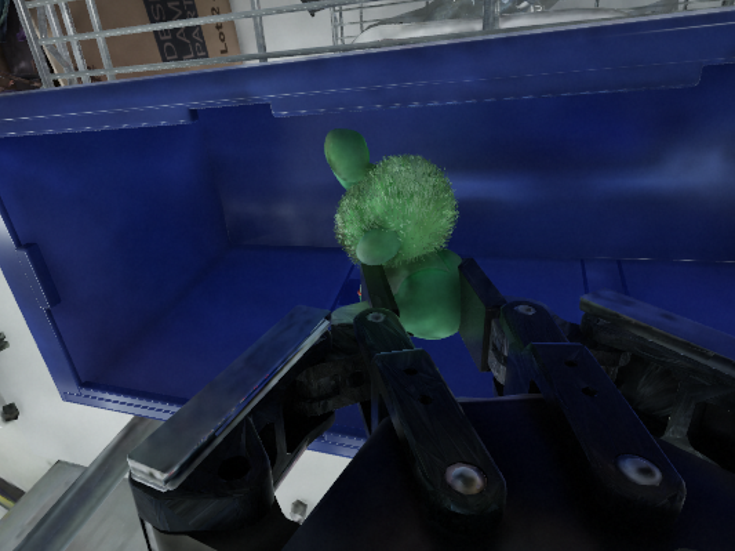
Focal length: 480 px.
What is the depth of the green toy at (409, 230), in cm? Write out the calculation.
Real size: about 4.1 cm
Edges: (338, 240), (453, 225)
Size in the image = sqrt((453 - 338)^2 + (240 - 225)^2) = 116 px
Distance from the camera = focal length * real size / size in the image = 480 * 4.1 / 116 = 17.0 cm
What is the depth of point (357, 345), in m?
0.124
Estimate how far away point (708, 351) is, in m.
0.097
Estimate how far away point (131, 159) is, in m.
0.241
